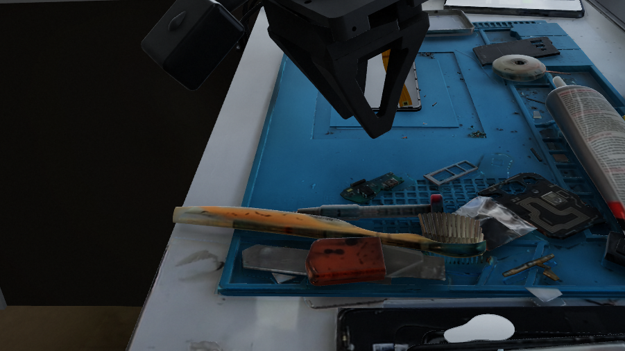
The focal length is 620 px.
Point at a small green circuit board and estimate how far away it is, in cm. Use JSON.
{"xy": [363, 188], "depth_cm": 42.9}
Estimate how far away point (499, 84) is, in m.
0.580
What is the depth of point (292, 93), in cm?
58.1
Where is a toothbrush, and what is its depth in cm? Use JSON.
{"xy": [461, 234], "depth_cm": 36.7}
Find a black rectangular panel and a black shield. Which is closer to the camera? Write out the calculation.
Black rectangular panel: at (487, 54), depth ≈ 63.3 cm
Black shield: at (564, 215), depth ≈ 39.1 cm
Comparison: 39.1 < 63.3
Answer: black shield
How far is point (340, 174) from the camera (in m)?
0.453
